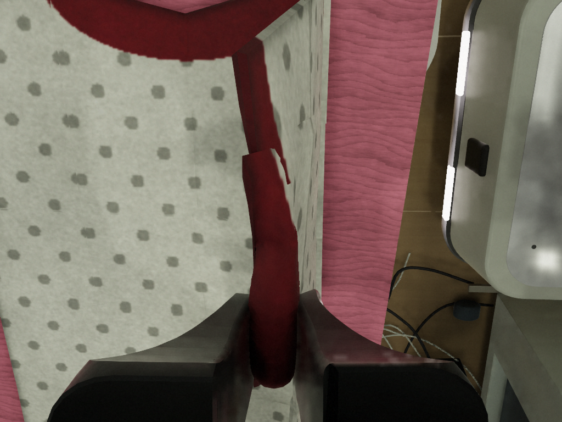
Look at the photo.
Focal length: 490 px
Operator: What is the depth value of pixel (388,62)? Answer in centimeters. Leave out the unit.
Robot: 26.7
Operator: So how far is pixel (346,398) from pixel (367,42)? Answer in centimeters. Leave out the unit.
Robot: 23.3
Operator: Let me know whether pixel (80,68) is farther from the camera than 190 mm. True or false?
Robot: true
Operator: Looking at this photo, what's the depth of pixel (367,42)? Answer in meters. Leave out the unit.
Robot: 0.264
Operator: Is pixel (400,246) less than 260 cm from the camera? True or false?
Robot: true
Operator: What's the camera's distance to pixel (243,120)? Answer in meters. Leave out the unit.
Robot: 0.123
